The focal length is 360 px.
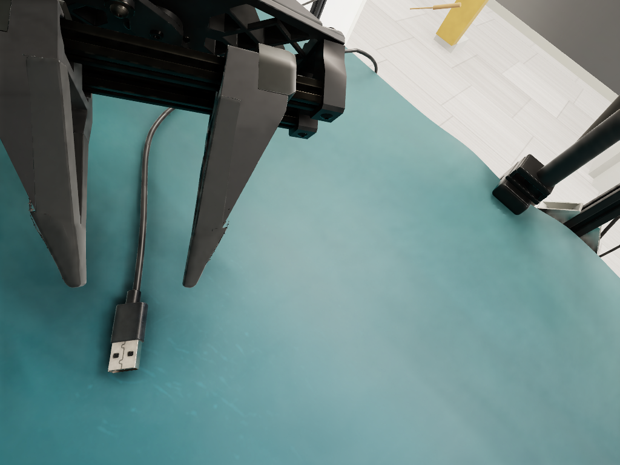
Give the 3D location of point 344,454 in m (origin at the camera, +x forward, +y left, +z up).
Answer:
(0.181, -0.017, -0.110)

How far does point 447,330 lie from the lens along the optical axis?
0.810 ft

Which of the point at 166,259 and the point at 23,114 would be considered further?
the point at 166,259

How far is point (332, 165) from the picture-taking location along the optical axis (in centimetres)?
29.5

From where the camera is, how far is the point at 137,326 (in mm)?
168

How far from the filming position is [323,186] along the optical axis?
0.278m

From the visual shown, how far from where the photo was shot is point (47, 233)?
0.123 meters

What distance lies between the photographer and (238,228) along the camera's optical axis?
0.754ft

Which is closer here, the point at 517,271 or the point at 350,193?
the point at 350,193

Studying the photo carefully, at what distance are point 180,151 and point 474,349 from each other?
0.786 ft

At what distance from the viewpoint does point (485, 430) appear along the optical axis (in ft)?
0.712

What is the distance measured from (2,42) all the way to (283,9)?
0.091m

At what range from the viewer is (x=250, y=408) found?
17.7 cm

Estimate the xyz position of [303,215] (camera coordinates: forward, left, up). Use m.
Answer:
(0.255, 0.005, 0.012)

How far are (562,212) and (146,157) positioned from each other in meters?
0.378

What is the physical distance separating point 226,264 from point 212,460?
9.7 cm

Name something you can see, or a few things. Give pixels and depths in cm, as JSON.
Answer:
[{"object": "black usb plug", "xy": [135, 323], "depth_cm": 16.9}, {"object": "thin dark cable", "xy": [142, 232], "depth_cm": 19.9}]

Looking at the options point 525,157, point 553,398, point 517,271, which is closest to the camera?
point 553,398
